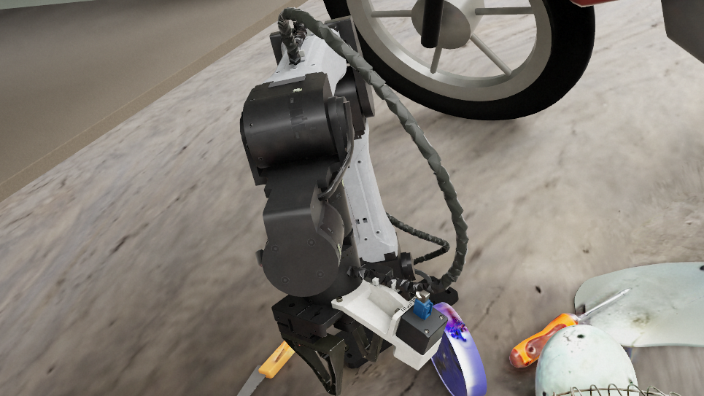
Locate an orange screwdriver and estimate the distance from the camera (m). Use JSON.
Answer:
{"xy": [538, 342], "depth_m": 0.903}

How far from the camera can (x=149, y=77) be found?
88.04 inches

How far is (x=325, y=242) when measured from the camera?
507 millimetres

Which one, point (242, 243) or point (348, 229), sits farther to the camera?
point (242, 243)

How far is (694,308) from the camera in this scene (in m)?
0.920

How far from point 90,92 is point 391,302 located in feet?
6.307

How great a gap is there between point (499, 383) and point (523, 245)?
11.56 inches

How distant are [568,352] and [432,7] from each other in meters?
0.675

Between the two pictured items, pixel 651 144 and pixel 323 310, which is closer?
pixel 323 310

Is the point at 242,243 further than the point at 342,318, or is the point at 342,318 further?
the point at 242,243

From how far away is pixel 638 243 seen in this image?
106.4 cm

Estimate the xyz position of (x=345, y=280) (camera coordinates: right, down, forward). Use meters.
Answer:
(-0.006, 0.071, 0.606)

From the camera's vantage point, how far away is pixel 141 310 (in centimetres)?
122.1

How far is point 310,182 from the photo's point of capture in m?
0.540

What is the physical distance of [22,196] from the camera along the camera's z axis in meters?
1.765

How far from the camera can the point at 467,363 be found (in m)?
0.813

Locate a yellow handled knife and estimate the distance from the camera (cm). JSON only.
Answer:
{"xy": [270, 365], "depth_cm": 100.7}

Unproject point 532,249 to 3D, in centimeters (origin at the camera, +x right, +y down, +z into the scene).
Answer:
(28.5, 8.1, 111.2)

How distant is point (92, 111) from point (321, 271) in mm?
1755
